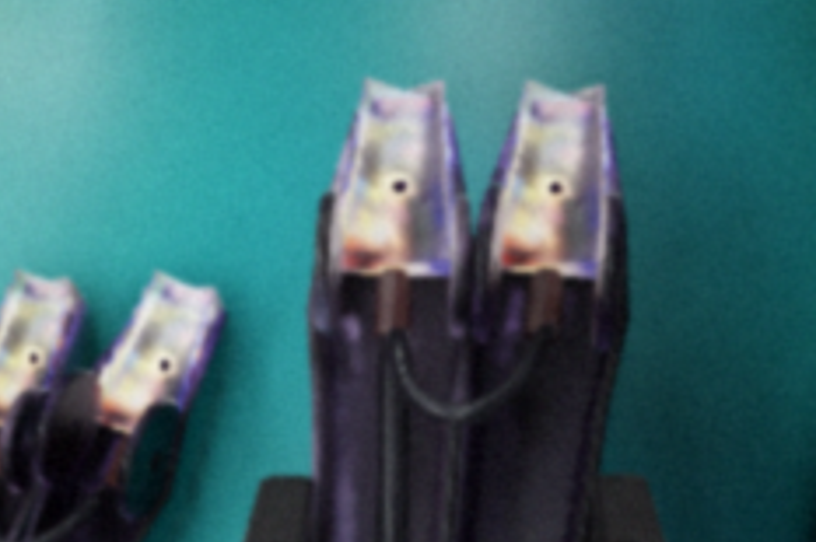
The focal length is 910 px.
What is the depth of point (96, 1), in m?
0.279
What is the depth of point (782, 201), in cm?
23.7
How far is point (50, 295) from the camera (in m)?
0.213
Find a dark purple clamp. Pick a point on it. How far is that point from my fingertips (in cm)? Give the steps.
Where the fingertips would meet: pixel (452, 515), depth ≈ 13.9 cm
Dark purple clamp: pixel (432, 522), depth ≈ 14.8 cm
Forward = object depth - fingertip depth = 14.8 - 13.9 = 0.9 cm
Right of the fingertips ≈ -0.3 cm
Down from the fingertips ≈ 0.5 cm
Straight-line distance = √(forward² + right² + down²) = √(0.9² + (-0.3)² + 0.5²) = 1.1 cm
